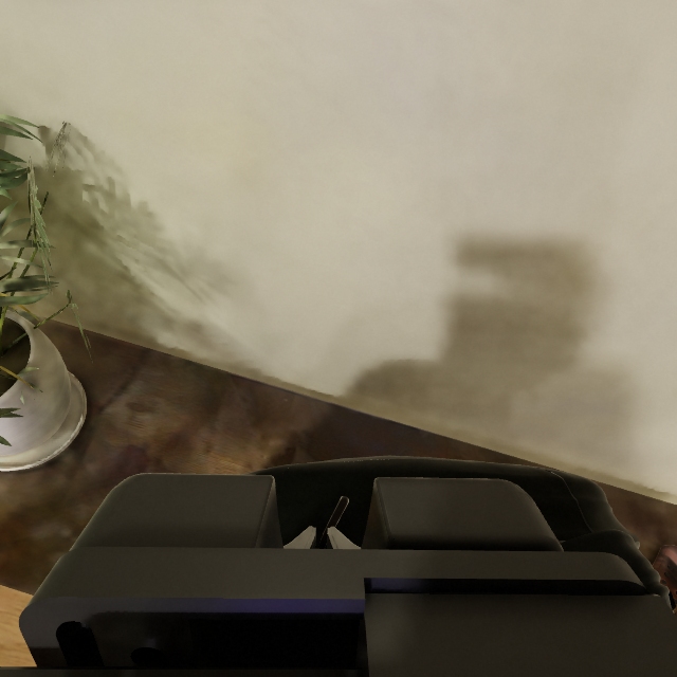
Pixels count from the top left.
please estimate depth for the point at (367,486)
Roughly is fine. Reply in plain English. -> The z-distance from the camera to the point at (367,486) is 21 cm.
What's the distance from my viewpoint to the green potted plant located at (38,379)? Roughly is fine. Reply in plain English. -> From the lens, the green potted plant located at (38,379) is about 46 cm away.
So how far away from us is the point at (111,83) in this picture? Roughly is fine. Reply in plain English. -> Seen from the camera, the point at (111,83) lies at a depth of 32 cm.
